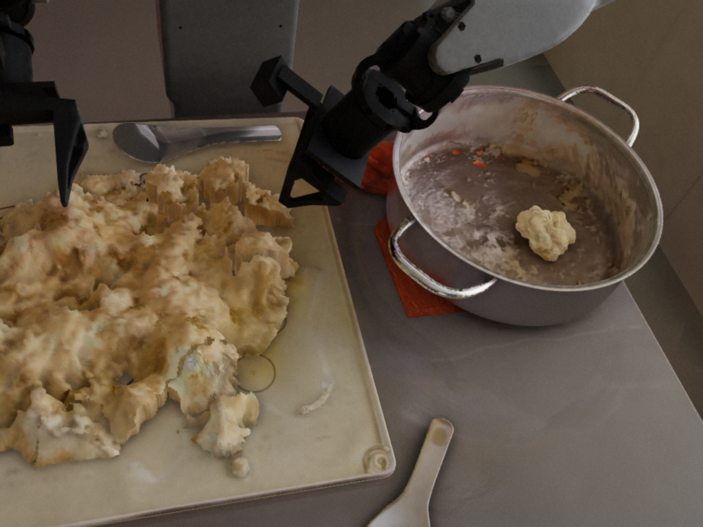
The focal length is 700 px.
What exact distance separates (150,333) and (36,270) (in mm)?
143

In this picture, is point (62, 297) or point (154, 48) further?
point (154, 48)

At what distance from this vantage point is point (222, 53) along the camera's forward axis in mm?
984

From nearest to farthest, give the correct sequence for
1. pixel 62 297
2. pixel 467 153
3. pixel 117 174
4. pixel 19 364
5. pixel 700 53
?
pixel 19 364 < pixel 62 297 < pixel 117 174 < pixel 467 153 < pixel 700 53

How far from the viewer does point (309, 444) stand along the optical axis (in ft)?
2.224

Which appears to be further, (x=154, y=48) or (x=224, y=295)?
(x=154, y=48)

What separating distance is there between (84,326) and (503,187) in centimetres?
54.9

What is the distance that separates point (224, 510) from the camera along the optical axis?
2.069 feet

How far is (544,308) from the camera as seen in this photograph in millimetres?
756

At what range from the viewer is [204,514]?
2.052ft

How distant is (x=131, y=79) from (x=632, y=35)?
165.5 centimetres

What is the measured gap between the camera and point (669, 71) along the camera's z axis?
2.134 m

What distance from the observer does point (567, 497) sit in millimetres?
686

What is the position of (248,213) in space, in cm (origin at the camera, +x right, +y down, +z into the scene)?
(-12.0, -5.9, 81.8)

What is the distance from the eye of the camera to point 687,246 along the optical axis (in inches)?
83.90

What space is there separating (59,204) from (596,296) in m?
0.586

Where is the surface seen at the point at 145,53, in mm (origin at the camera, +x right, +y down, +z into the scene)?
(-714, -731, 2435)
